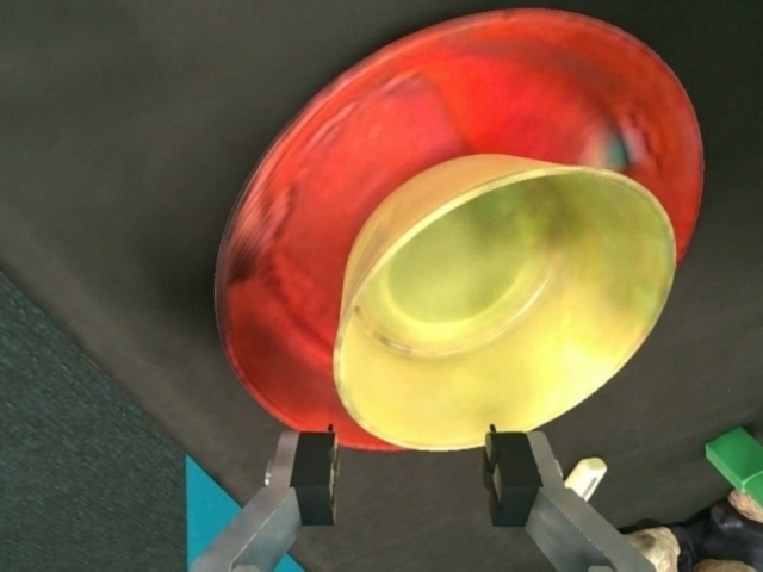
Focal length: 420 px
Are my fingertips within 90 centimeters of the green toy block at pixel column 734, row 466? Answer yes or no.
Yes
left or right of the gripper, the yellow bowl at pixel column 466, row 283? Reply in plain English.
Right, as far as I can tell.
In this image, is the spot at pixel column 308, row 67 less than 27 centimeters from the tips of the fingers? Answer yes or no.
Yes
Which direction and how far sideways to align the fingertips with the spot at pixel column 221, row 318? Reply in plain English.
6.1 centimeters left, more or less.
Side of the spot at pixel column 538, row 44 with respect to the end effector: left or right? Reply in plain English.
My answer: right.
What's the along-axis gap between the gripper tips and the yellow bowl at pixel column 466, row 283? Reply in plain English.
7.9 centimeters more.
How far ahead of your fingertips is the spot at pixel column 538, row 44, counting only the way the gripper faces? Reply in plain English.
7.0 centimeters along the approach axis.
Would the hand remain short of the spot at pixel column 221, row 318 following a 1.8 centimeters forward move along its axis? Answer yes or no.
Yes
